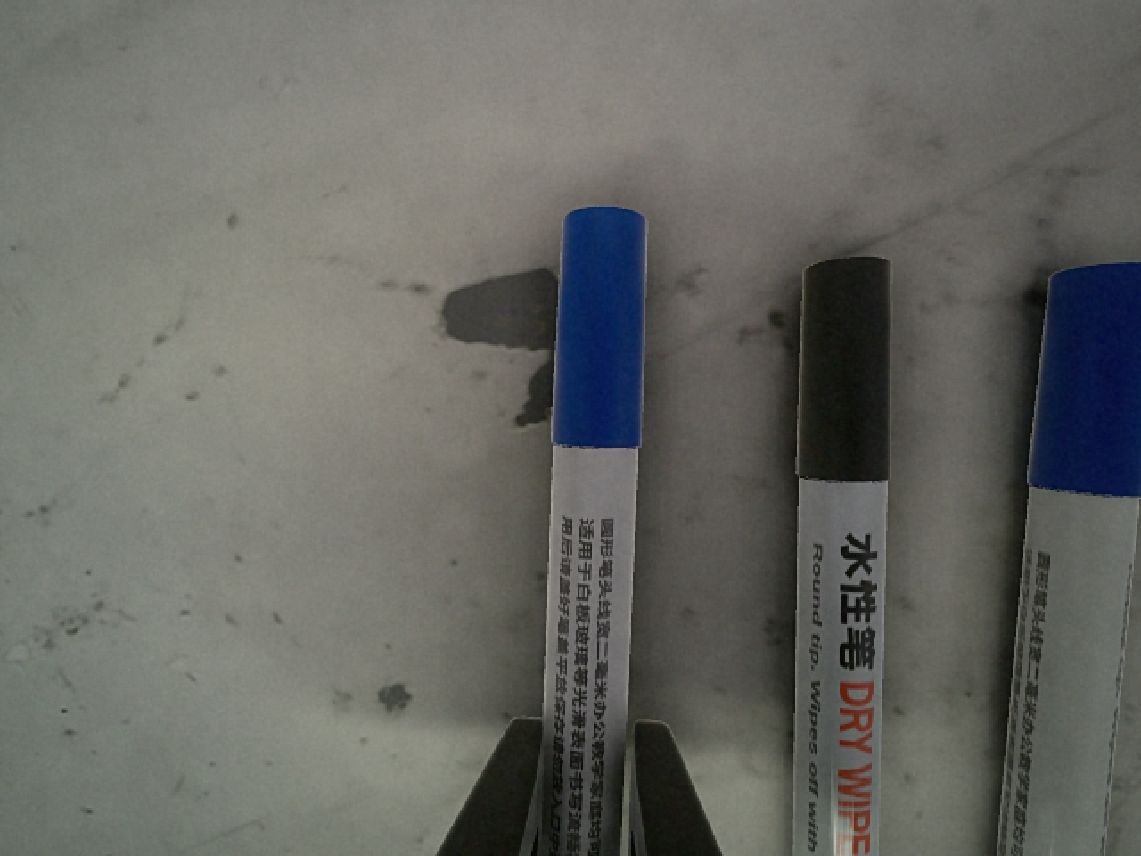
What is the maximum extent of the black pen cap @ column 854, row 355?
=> 1.3 in.
